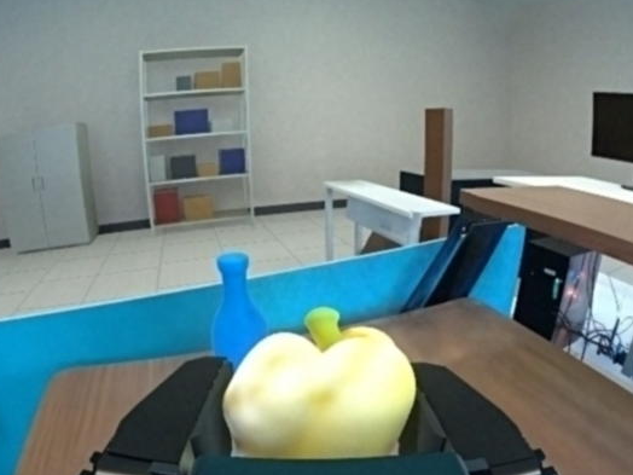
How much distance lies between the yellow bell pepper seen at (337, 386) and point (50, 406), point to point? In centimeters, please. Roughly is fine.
28
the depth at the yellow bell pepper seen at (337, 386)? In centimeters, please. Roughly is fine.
7
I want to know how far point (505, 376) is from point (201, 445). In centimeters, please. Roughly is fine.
28
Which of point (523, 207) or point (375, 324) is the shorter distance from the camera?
point (523, 207)
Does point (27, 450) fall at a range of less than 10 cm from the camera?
no
